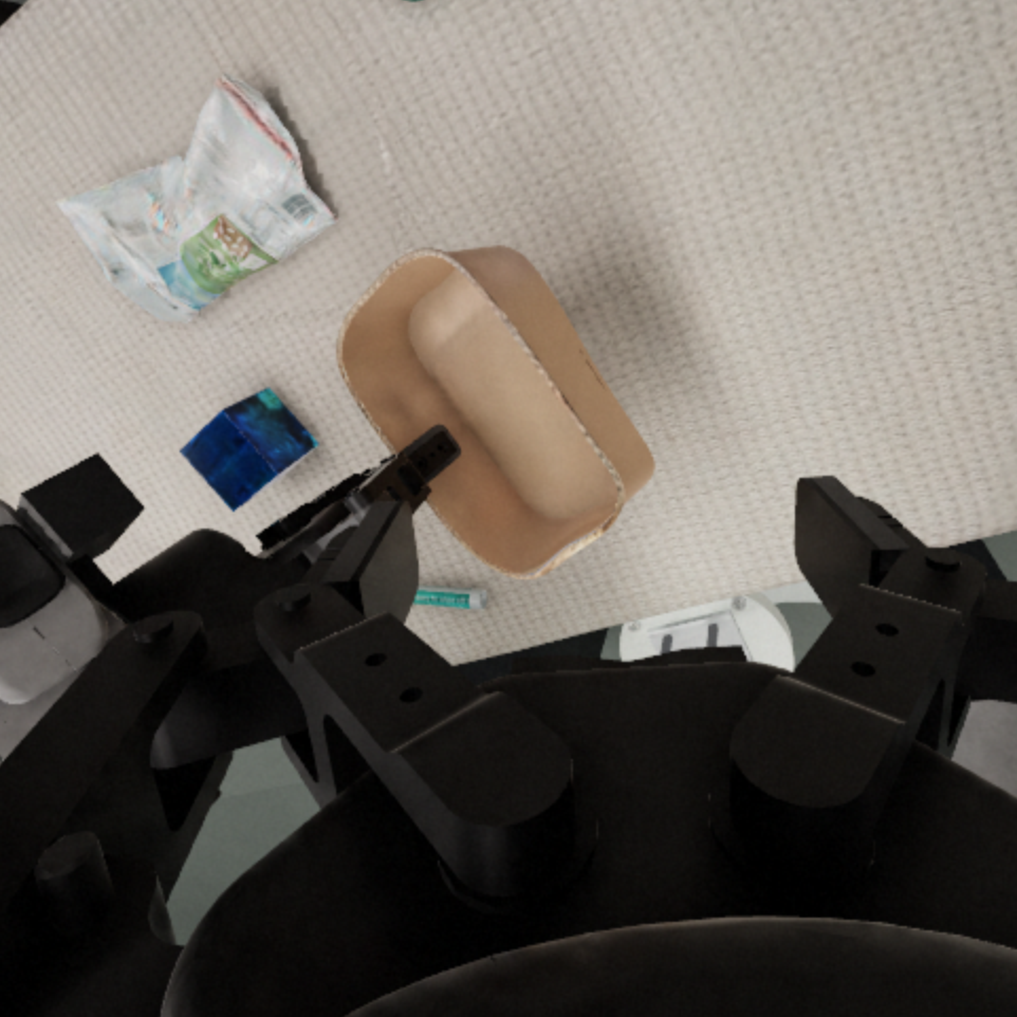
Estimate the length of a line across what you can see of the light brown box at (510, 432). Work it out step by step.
Actual size ≈ 16.7 cm
Edges: (395, 260), (585, 545)
Size in the image = √((585 - 395)² + (545 - 260)²) = 343 px
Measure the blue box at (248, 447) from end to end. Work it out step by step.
Actual size ≈ 6.5 cm
Edges: (217, 412), (277, 479)
Size in the image = √((277 - 217)² + (479 - 412)²) = 90 px
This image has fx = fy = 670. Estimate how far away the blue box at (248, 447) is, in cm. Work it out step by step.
Depth = focal length · actual size / size in the image = 670 · 6.5 / 90 = 48.4 cm
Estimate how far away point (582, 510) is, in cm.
39.1
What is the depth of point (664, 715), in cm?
7.7
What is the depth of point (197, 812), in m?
0.093
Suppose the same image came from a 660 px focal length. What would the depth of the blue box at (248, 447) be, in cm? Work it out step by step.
Depth = focal length · actual size / size in the image = 660 · 6.5 / 90 = 47.7 cm
